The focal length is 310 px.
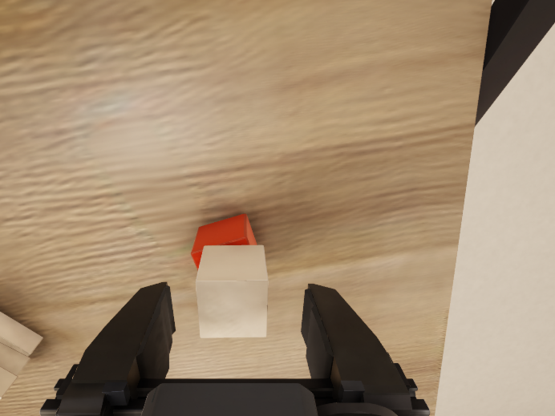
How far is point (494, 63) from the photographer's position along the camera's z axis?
0.525 ft

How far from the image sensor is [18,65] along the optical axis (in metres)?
0.135

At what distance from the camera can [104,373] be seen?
73 mm

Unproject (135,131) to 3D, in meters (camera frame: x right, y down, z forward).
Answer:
(-0.073, -0.039, 0.152)

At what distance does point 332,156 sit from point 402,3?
2.81 inches

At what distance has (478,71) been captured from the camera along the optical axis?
162 millimetres

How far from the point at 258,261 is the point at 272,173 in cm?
5.5

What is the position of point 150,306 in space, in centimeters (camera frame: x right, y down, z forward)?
(-4.3, 3.3, 9.8)

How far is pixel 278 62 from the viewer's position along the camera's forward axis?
0.149 m

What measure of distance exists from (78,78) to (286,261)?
0.146m

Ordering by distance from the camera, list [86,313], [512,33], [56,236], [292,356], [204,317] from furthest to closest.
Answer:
[292,356]
[86,313]
[56,236]
[512,33]
[204,317]

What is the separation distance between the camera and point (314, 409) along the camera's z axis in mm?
50

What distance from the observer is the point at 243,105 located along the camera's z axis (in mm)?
154

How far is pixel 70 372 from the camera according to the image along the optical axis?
0.080 meters

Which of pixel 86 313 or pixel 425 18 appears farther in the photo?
pixel 86 313

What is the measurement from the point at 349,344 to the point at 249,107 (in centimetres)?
11.6

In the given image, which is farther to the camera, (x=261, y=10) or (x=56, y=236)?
(x=56, y=236)
